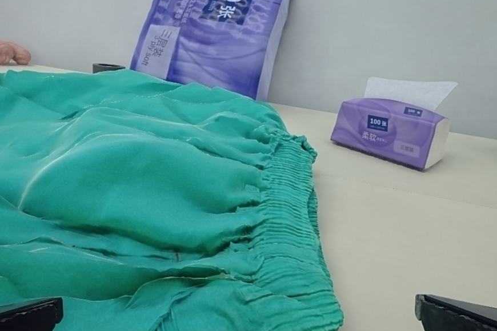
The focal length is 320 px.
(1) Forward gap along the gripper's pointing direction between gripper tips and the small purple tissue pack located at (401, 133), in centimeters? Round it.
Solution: 30 centimeters.
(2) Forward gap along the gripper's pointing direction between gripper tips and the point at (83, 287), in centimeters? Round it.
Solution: 3 centimeters.
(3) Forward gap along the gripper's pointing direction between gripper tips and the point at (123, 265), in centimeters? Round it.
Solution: 4 centimeters.
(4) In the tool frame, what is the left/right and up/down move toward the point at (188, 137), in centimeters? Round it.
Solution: The sideways and vertical offset from the gripper's axis to the point at (188, 137) is 4 centimeters to the left and 3 centimeters up.
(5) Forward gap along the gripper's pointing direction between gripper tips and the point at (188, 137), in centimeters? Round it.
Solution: 13 centimeters.
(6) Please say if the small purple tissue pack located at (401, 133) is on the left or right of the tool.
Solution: Hmm, right.
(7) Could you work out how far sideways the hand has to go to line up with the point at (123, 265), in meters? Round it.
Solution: About 0.05 meters to the left.
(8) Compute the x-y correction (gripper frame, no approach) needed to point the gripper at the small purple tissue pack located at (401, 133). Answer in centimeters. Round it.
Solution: It's 17 centimeters to the right and 2 centimeters up in the gripper's frame.
